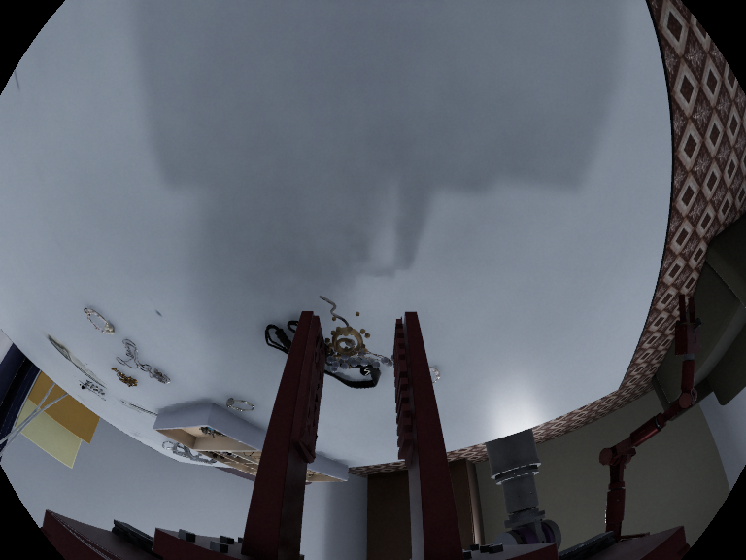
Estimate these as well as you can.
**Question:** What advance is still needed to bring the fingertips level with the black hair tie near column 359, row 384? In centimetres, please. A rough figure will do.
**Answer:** Roughly 3 centimetres.

